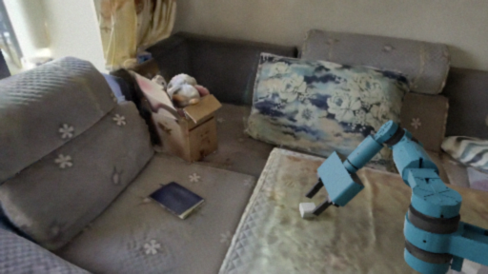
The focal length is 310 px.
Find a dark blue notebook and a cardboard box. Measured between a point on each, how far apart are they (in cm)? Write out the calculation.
Dark blue notebook: at (182, 197), depth ~ 140.9 cm
Cardboard box: at (184, 102), depth ~ 147.5 cm
Gap across the image ~ 44.6 cm
Depth gap = 147.5 - 140.9 = 6.6 cm
Total distance = sqrt(gap across the image**2 + depth gap**2) = sqrt(44.6**2 + 6.6**2) = 45.1 cm
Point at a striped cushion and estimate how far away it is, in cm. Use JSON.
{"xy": [468, 152], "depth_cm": 169.1}
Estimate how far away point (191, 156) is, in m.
1.647
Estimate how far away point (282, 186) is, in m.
1.036
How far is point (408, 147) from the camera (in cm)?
67.2
